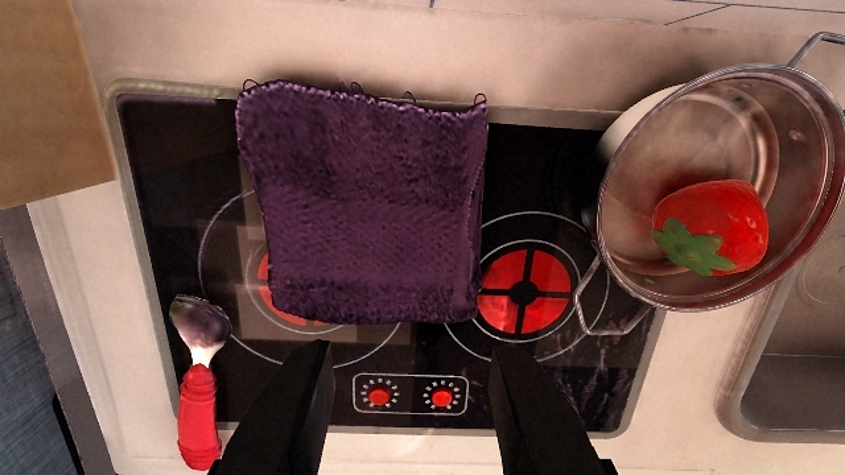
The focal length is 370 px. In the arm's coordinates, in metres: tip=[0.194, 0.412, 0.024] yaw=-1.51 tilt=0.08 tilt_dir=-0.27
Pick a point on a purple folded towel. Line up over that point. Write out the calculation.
Purple folded towel: pixel (403, 231)
Spot straight below the gripper: (415, 292)
Error right in the picture ≈ -0.005 m
Error up in the picture ≈ 0.030 m
Picture right, in the arm's axes = (cos(yaw), sin(yaw)) = (cos(-1.51), sin(-1.51)) = (0.061, -0.998)
Picture up, in the arm's axes = (-sin(yaw), cos(yaw)) = (0.998, 0.061)
Move = error right × picture right + error up × picture up = -0.005 × (0.061, -0.998) + 0.030 × (0.998, 0.061) = (0.030, 0.007) m
Target = tip + move = (0.194, 0.412) + (0.030, 0.007) = (0.224, 0.419) m
Length of the move = √(0.030² + 0.007²) = 0.031 m
Lined up to begin with (within 0.02 m)? 0.031 ≥ 0.02, so no
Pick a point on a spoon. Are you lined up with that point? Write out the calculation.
Spoon: pixel (200, 414)
Spot straight below the gripper: (415, 292)
Error right in the picture ≈ -0.120 m
Error up in the picture ≈ -0.076 m
Picture right, in the arm's axes = (cos(yaw), sin(yaw)) = (cos(-1.51), sin(-1.51)) = (0.061, -0.998)
Picture up, in the arm's axes = (-sin(yaw), cos(yaw)) = (0.998, 0.061)
Move = error right × picture right + error up × picture up = -0.120 × (0.061, -0.998) + (-0.076) × (0.998, 0.061) = (-0.083, 0.115) m
Target = tip + move = (0.194, 0.412) + (-0.083, 0.115) = (0.111, 0.527) m
Length of the move = √((-0.083)² + 0.115²) = 0.142 m
Lined up (within 0.02 m)? 0.142 ≥ 0.02, so no
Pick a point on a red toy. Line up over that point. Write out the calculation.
Red toy: pixel (724, 218)
Spot straight below the gripper: (415, 292)
Error right in the picture ≈ 0.121 m
Error up in the picture ≈ 0.044 m
Picture right, in the arm's axes = (cos(yaw), sin(yaw)) = (cos(-1.51), sin(-1.51)) = (0.061, -0.998)
Picture up, in the arm's axes = (-sin(yaw), cos(yaw)) = (0.998, 0.061)
Move = error right × picture right + error up × picture up = 0.121 × (0.061, -0.998) + 0.044 × (0.998, 0.061) = (0.051, -0.118) m
Target = tip + move = (0.194, 0.412) + (0.051, -0.118) = (0.245, 0.294) m
Length of the move = √(0.051² + (-0.118)²) = 0.129 m
Lined up to begin with (within 0.02 m)? 0.129 ≥ 0.02, so no
